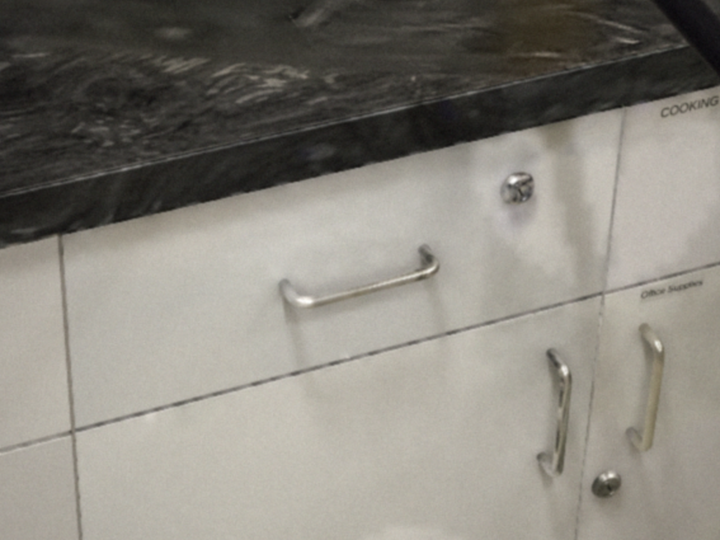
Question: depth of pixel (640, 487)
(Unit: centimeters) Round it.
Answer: Close to 178 centimetres.

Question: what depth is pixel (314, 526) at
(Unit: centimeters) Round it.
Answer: 165 centimetres, roughly.

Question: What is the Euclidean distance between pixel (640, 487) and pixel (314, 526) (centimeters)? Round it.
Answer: Roughly 28 centimetres.

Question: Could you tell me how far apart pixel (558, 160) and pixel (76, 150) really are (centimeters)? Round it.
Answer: ~34 centimetres

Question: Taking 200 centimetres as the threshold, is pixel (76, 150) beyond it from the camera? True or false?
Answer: False

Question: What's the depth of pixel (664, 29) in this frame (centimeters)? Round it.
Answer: 153 centimetres, roughly.

